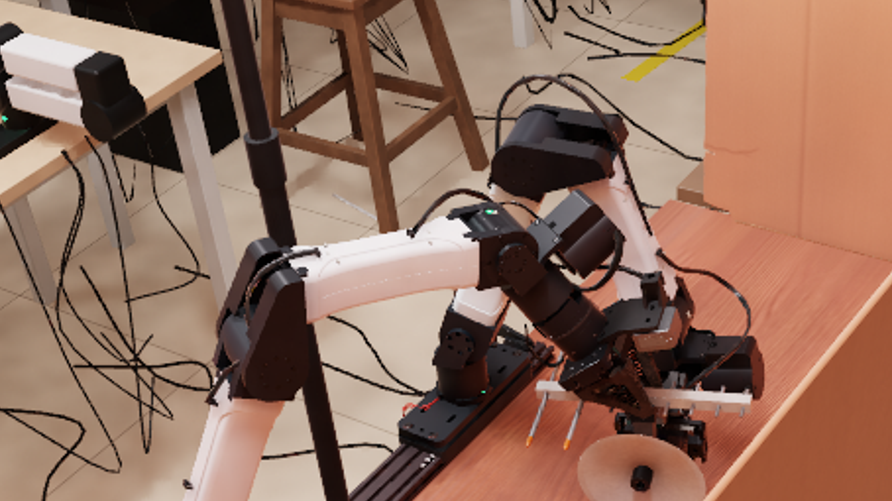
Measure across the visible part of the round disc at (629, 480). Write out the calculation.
Physical span ≈ 14.0 cm
Endpoints: (577, 480), (705, 480)
Apparent span = 705 - 577 = 128 px
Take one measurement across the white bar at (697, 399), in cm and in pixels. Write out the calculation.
Physical span ≈ 10.4 cm
Endpoints: (650, 402), (752, 397)
Apparent span = sqrt((752 - 650)^2 + (402 - 397)^2) = 102 px
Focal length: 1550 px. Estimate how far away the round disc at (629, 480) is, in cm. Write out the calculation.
Depth = focal length * physical span / apparent span = 1550 * 14.0 / 128 = 169.5 cm
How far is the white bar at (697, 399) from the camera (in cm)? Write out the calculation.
Depth = focal length * physical span / apparent span = 1550 * 10.4 / 102 = 158.0 cm
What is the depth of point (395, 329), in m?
3.403
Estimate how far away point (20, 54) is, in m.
2.528
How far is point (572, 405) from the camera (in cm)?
195.5
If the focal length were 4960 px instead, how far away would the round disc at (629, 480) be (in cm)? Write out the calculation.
Depth = focal length * physical span / apparent span = 4960 * 14.0 / 128 = 542.5 cm
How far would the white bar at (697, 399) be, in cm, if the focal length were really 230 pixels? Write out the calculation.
Depth = focal length * physical span / apparent span = 230 * 10.4 / 102 = 23.5 cm
